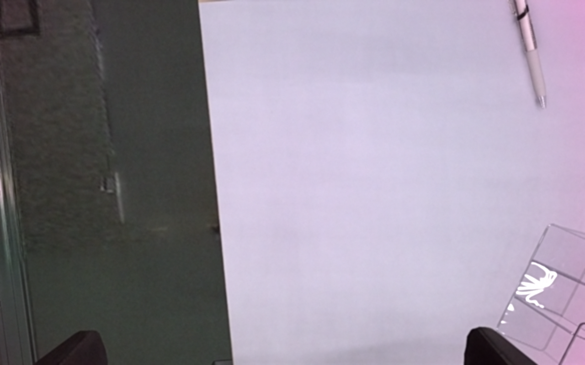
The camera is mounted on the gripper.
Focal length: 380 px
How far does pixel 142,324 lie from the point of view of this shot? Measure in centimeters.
105.2 centimeters
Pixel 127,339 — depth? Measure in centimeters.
105.5 centimeters
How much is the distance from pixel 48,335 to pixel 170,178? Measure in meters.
0.562 meters
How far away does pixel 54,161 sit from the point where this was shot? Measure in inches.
39.8 inches
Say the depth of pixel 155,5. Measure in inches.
38.5 inches
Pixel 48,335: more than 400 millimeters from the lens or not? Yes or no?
Yes
